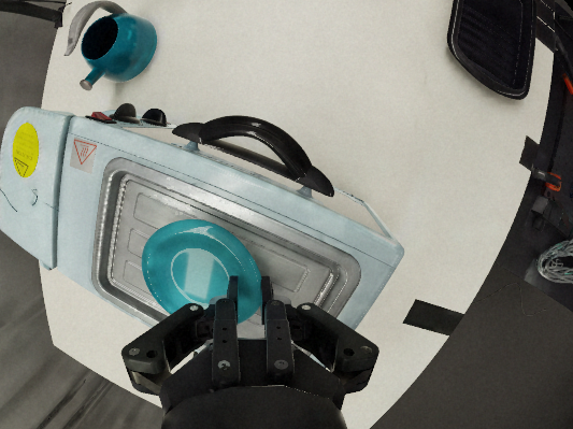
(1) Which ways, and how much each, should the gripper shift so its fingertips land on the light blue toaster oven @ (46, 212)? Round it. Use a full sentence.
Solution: The three-part move needed to put the fingertips on the light blue toaster oven @ (46, 212) is 9 inches to the left, 2 inches up and 2 inches forward.
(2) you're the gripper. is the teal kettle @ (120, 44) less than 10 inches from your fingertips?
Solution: Nope.
